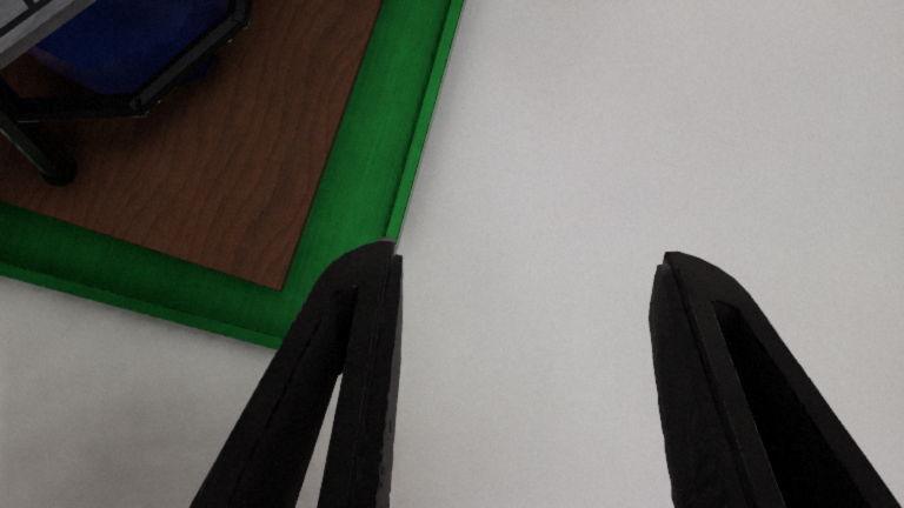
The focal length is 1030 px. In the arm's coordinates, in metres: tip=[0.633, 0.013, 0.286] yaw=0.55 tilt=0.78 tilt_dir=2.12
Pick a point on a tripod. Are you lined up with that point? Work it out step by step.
Tripod: pixel (27, 138)
Going straight down, the gripper lands at: (478, 353)
Error right in the picture ≈ -0.123 m
Error up in the picture ≈ 0.050 m
Picture right, in the arm's axes = (cos(yaw), sin(yaw)) = (cos(0.55), sin(0.55)) = (0.853, 0.523)
Picture up, in the arm's axes = (-sin(yaw), cos(yaw)) = (-0.523, 0.853)
Move = error right * picture right + error up * picture up = -0.123 * (0.853, 0.523) + 0.050 * (-0.523, 0.853) = (-0.131, -0.022) m
Goal = tip + move = (0.633, 0.013) + (-0.131, -0.022) = (0.502, -0.009) m
Distance to move = sqrt((-0.131)^2 + (-0.022)^2) = 0.133 m
Lined up (within 0.02 m)? 0.133 >= 0.02, so no
